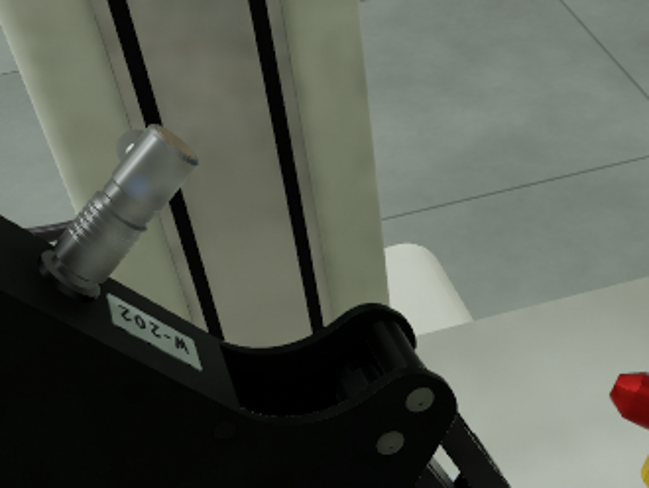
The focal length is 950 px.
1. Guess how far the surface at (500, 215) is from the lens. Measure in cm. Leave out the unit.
165.3
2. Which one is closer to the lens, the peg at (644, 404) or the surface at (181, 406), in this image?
surface at (181, 406)
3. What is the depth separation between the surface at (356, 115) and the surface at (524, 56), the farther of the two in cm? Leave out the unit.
140.9
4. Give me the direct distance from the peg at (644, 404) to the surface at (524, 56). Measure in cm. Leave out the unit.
190.5
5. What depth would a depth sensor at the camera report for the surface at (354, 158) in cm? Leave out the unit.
65.7
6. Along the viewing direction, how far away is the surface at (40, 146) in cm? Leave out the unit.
198.8
